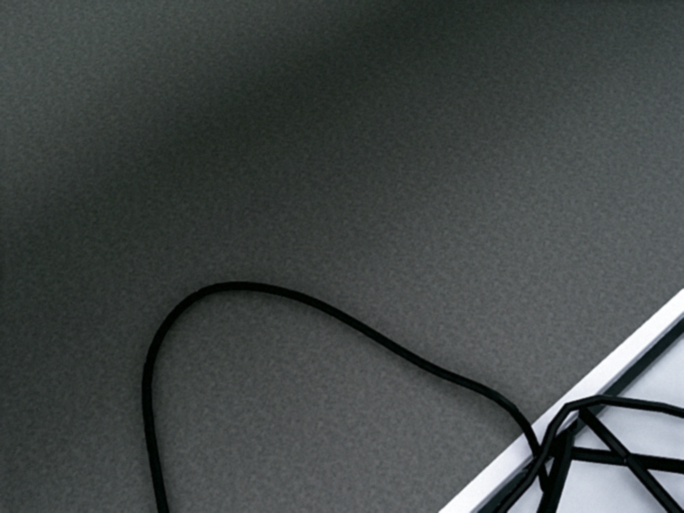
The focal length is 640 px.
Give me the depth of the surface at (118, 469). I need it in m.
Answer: 0.242
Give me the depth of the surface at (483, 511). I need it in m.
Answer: 0.348
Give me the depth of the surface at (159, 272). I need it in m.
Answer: 0.278
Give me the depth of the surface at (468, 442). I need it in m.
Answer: 0.248
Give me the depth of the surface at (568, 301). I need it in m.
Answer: 0.274
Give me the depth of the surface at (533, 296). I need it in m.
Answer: 0.274
